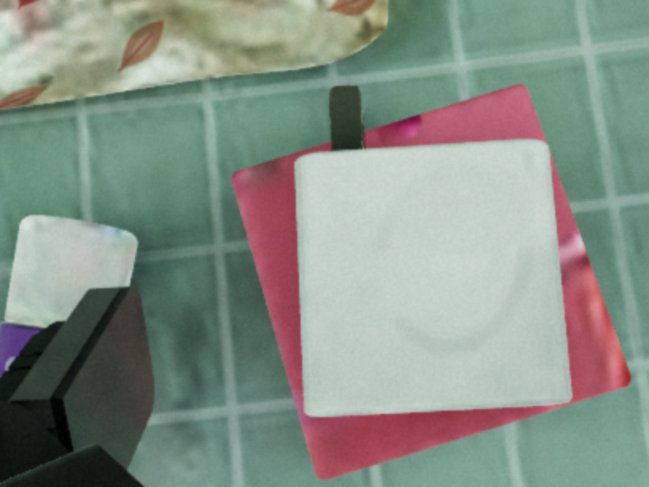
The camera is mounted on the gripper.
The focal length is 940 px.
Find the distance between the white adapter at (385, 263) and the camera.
17.7 centimetres.

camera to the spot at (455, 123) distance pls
20.9 centimetres.

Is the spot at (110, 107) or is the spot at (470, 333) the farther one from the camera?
The spot at (110, 107).

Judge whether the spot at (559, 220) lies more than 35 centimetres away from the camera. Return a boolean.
False

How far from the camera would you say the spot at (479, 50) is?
28.7 centimetres.

